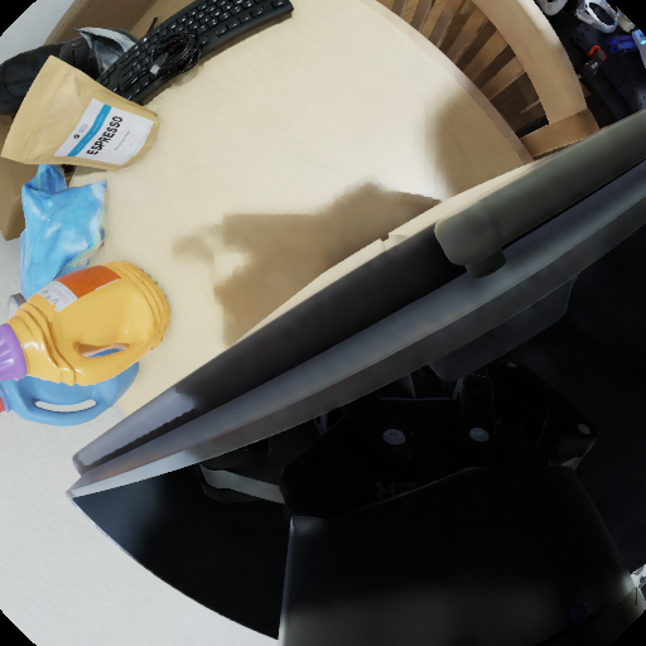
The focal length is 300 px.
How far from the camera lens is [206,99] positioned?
319mm

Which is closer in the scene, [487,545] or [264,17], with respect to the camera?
[487,545]

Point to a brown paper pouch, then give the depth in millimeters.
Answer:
(110,131), 270 millimeters

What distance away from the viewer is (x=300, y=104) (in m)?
0.31

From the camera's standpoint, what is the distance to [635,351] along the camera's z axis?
0.326ft

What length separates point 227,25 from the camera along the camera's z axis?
252 millimetres

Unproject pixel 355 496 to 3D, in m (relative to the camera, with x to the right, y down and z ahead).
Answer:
(0.008, 0.041, 0.061)

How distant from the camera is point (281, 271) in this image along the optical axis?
38.9 cm

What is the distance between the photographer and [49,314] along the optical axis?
253 mm

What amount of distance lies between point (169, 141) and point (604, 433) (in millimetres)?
555

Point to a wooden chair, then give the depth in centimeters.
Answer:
(577, 120), 18.3 centimeters

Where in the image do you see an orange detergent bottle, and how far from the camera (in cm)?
(97, 322), 31.9 cm

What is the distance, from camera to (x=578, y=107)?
0.17m

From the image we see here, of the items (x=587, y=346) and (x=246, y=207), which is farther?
(x=246, y=207)

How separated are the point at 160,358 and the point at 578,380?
22.15 inches

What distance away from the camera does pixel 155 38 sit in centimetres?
26.1

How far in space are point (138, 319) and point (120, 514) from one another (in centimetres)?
38.0

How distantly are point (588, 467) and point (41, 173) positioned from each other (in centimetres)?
72.2

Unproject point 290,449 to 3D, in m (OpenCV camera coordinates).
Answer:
(-0.017, 0.068, 0.150)

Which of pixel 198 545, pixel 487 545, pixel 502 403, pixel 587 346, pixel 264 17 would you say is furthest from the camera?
pixel 264 17
